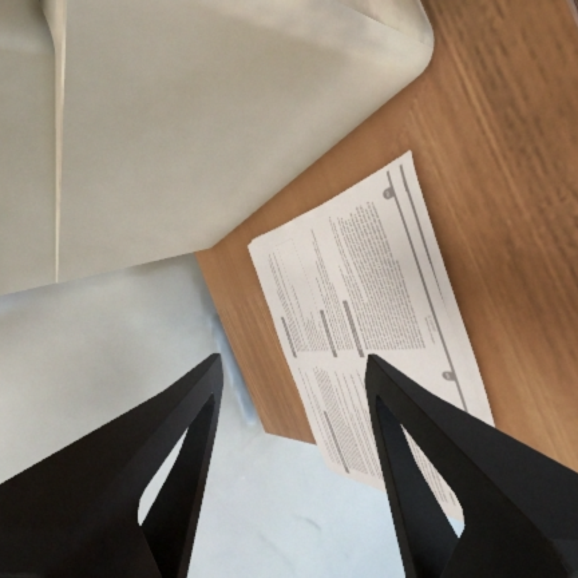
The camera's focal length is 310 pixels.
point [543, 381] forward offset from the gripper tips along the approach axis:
2.2 inches
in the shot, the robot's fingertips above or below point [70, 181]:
below
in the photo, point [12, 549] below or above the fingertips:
below
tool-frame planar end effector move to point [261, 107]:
0.7 inches left and 3.6 inches up
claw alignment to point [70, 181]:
4.6 inches left and 2.2 inches up
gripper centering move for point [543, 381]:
6.2 inches right and 2.3 inches down
